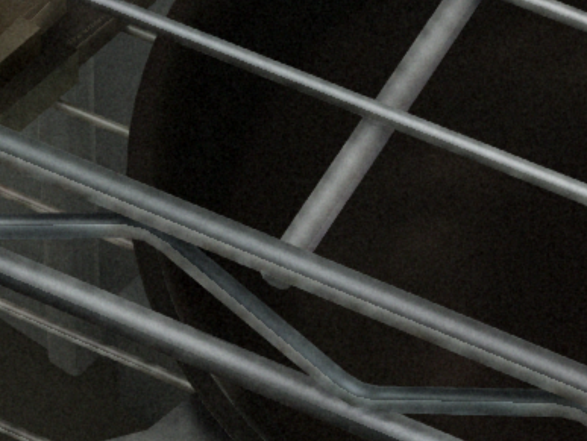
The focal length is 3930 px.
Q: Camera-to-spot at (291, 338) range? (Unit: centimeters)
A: 55.1
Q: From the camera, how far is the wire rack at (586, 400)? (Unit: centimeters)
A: 52.5
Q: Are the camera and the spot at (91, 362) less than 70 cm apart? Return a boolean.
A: False
